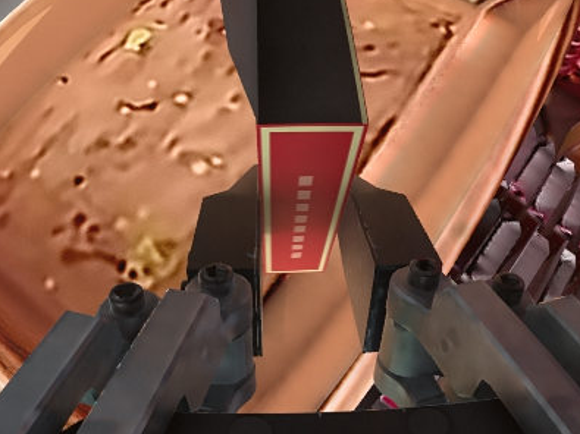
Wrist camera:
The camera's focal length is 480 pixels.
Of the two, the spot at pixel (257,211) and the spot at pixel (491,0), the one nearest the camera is the spot at pixel (257,211).
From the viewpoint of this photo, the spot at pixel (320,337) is 223mm away.
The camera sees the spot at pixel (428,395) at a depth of 71mm.
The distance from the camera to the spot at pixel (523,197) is 328mm.
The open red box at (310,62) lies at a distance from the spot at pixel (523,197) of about 294mm.
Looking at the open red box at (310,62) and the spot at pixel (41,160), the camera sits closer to the open red box at (310,62).
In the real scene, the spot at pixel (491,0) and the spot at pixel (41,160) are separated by 350mm, point to point.
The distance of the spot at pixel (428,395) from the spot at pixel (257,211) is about 46mm.
